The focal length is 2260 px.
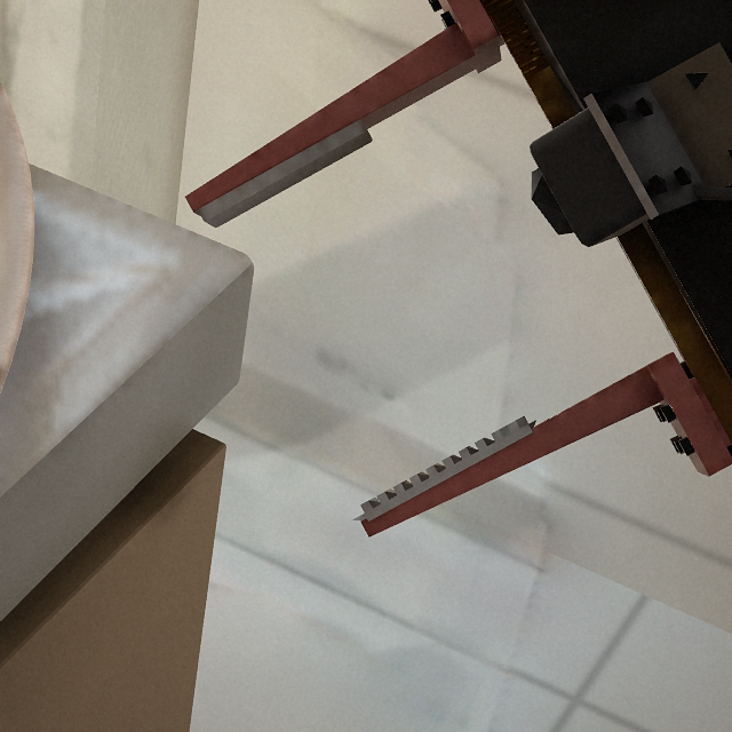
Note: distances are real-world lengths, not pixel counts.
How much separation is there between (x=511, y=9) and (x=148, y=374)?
0.367ft

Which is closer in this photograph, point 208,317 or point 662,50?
point 662,50

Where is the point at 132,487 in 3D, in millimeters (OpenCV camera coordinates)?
(-52, 27, 502)

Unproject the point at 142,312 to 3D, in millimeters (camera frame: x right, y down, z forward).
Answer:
(-49, -12, 497)

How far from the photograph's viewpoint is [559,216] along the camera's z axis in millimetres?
452

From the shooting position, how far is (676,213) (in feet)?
1.54

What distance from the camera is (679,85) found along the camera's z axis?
46.8 cm

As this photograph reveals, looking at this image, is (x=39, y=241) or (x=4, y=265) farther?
(x=39, y=241)

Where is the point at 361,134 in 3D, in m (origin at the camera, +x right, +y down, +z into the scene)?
(-0.001, -0.050, 0.488)

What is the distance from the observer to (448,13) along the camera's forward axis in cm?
49.2

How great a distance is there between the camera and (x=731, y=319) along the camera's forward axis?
46.8cm

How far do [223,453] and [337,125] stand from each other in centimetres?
9.0

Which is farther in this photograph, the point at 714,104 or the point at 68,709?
the point at 68,709

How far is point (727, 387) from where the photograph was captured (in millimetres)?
472

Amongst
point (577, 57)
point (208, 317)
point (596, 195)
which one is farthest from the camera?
point (208, 317)

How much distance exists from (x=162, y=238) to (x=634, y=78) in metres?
0.12

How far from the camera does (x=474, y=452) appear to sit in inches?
19.18

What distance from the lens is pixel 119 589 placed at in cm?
50.6

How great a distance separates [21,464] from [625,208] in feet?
0.43

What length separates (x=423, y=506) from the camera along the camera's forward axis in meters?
0.48

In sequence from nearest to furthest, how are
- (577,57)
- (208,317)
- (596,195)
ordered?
(596,195) < (577,57) < (208,317)

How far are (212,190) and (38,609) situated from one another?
3.83 inches

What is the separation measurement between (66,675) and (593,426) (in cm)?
12.8
